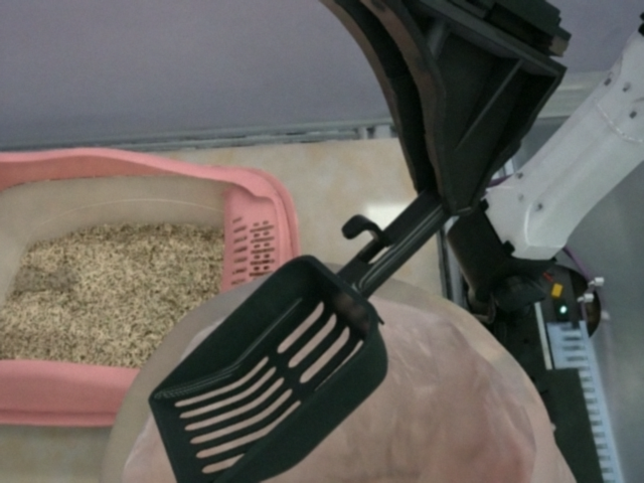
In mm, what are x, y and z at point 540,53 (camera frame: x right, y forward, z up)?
(94, 295, 80)

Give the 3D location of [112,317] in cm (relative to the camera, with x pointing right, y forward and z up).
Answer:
(-22.3, 73.4, -8.1)

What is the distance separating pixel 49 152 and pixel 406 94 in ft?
1.611

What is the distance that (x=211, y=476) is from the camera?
0.984ft

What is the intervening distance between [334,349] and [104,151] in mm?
353

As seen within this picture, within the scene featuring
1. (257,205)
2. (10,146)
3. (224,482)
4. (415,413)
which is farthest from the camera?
(10,146)

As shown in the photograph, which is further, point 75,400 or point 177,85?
point 177,85

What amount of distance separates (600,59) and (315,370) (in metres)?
0.603

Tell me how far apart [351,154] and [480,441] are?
0.491 meters

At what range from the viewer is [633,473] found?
0.622 m

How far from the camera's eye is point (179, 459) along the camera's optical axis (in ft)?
1.018

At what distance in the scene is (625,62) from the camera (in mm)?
487

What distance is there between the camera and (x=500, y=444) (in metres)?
0.388

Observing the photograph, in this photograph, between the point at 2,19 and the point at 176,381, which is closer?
the point at 176,381

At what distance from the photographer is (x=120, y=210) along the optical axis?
80.0cm

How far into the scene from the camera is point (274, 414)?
33.2cm

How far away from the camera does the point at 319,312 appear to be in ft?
1.505
